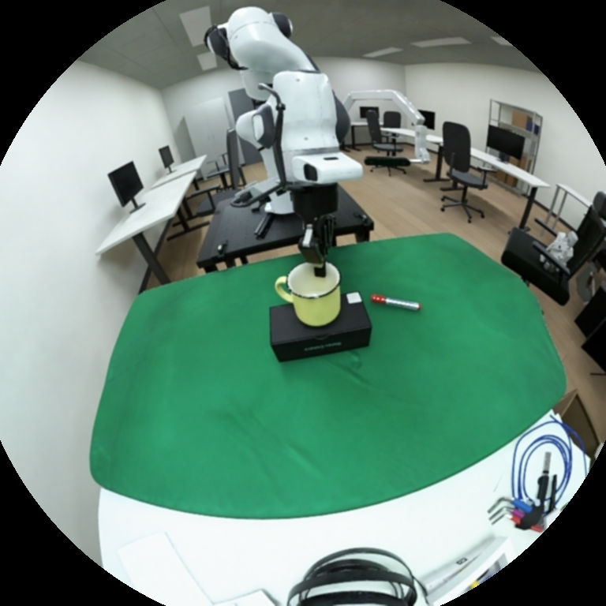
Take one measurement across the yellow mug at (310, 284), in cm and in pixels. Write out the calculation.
True span ~ 11.6 cm
Opposite edges: (295, 266), (336, 315)
Apparent span = sqrt((336 - 295)**2 + (315 - 266)**2) = 64 px
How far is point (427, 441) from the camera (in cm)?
32.3
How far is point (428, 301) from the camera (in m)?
0.538
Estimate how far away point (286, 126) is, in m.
0.244
